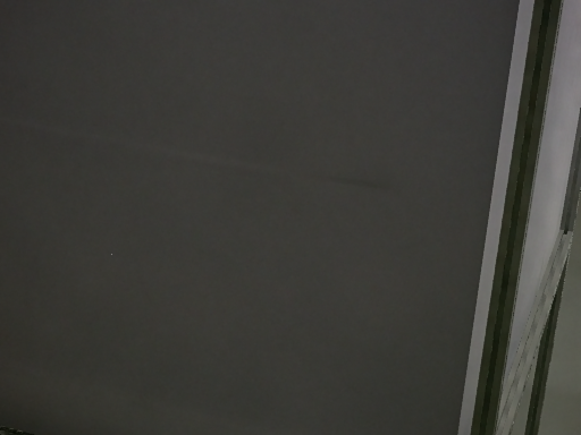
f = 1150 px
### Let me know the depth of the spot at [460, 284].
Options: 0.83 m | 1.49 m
1.49 m

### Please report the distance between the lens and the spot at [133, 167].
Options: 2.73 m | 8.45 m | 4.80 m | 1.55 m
1.55 m

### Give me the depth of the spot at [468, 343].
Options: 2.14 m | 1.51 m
1.51 m

